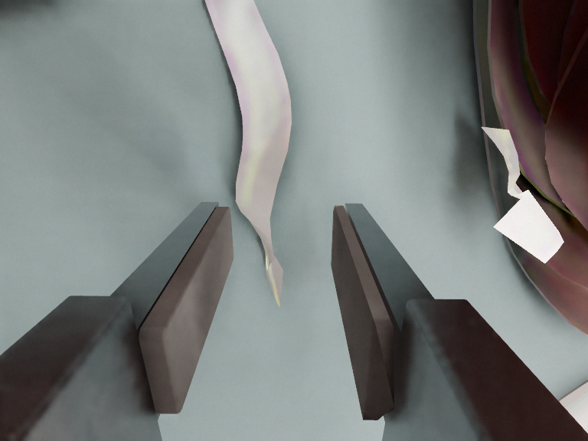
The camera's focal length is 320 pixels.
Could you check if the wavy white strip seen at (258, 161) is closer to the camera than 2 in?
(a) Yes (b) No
(b)
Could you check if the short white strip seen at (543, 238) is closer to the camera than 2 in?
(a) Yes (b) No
(b)
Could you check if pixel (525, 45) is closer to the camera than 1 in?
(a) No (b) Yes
(a)
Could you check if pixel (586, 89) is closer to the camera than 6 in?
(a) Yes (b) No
(a)
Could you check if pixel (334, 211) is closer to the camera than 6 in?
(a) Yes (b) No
(a)
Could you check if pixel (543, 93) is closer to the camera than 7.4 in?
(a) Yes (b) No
(a)
